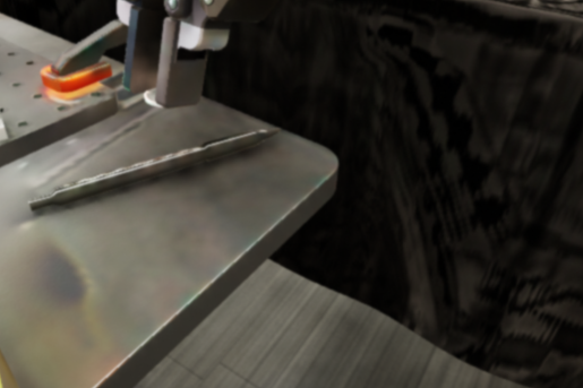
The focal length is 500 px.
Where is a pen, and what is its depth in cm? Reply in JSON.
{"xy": [41, 201], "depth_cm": 24.3}
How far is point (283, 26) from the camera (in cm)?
38.4
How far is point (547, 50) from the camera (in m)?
0.298
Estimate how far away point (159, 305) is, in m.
0.204
